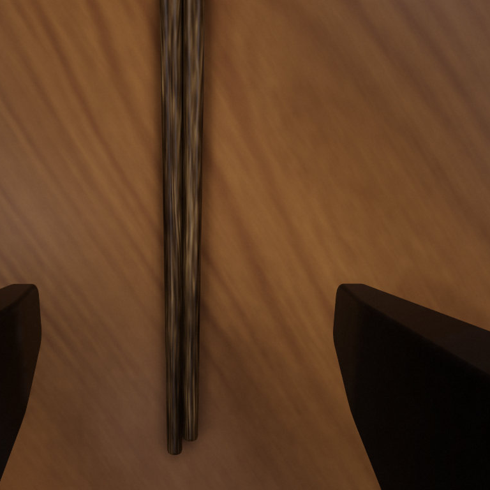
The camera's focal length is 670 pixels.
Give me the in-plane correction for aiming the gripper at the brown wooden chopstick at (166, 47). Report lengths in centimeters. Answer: Left: 0.4 centimetres, up: 4.1 centimetres
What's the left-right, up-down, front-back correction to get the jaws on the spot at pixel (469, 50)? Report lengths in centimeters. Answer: Right: 6.5 centimetres, up: 4.0 centimetres, forward: 5.6 centimetres
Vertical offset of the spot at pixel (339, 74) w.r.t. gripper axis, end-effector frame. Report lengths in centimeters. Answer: Up: 3.5 centimetres
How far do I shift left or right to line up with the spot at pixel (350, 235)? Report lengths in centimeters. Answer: Right: 3.9 centimetres
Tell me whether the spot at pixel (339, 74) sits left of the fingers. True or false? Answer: False
